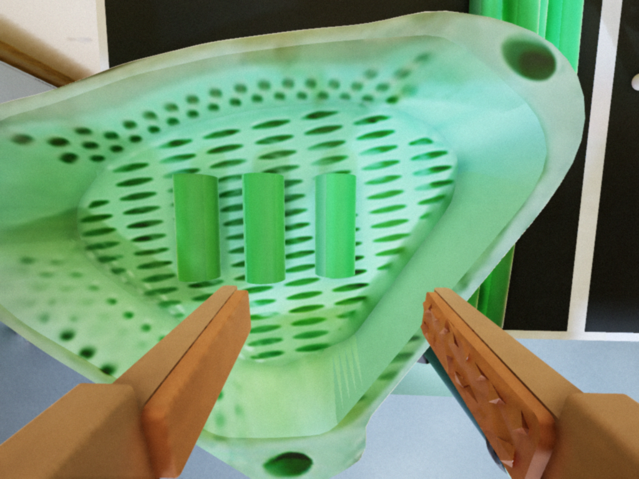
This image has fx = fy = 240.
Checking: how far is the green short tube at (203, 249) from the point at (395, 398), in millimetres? Roughly 1275 millimetres.
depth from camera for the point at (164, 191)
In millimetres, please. Estimated at 198 millimetres.
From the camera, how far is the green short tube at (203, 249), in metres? Looks like 0.173 metres.
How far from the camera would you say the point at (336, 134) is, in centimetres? I'd estimate 19.0 centimetres.
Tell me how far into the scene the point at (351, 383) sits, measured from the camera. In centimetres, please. I'd estimate 16.4 centimetres.
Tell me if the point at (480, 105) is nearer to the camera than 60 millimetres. no
